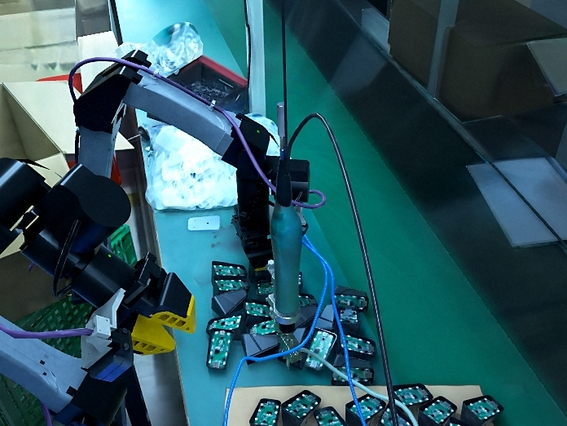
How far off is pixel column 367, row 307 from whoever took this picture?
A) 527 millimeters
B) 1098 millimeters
B
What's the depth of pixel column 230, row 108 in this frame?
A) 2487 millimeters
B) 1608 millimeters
B
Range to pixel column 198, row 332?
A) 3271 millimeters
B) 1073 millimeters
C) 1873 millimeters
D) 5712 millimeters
B
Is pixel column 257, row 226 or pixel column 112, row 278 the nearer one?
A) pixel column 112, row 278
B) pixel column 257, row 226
A
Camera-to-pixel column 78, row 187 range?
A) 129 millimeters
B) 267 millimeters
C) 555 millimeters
C
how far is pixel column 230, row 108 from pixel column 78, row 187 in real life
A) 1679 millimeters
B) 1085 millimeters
B
